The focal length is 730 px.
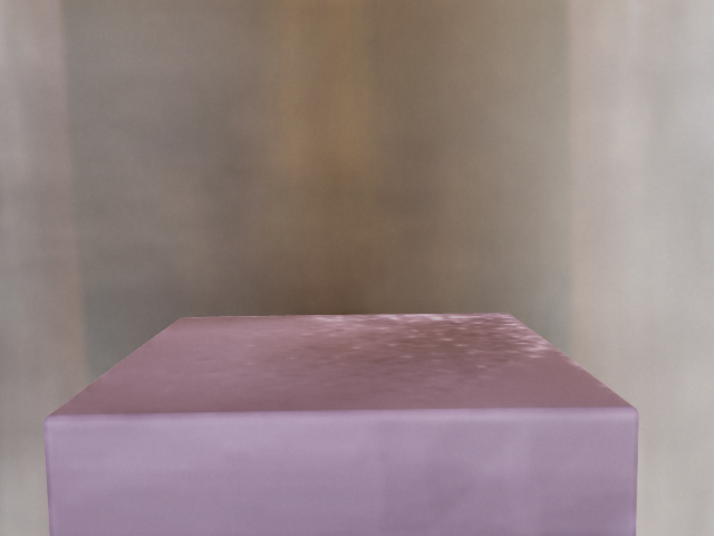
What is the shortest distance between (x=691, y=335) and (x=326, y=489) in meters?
0.125

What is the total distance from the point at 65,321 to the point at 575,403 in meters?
0.130

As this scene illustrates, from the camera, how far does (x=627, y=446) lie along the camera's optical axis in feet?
0.197

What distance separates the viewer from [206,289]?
16.0 centimetres

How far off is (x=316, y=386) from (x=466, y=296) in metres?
0.097

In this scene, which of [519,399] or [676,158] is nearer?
[519,399]

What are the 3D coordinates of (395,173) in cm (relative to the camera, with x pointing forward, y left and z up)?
(15.8, -0.8, 2.0)

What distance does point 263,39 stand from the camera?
15.6 cm

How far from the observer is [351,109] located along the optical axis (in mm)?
157

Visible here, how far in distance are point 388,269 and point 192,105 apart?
0.055 m

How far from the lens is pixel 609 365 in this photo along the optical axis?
16.1cm

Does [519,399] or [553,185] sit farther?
[553,185]

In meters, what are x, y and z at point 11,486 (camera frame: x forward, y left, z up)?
(0.164, 0.078, -0.049)

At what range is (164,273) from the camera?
0.526 feet

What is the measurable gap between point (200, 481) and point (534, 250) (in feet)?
0.373

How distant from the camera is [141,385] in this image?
2.70 inches

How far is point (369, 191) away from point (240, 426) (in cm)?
10.4

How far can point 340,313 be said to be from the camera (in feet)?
0.526

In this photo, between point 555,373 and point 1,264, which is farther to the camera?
point 1,264

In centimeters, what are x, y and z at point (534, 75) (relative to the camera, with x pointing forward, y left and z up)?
(15.6, -3.8, 4.1)

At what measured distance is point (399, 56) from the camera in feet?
0.513
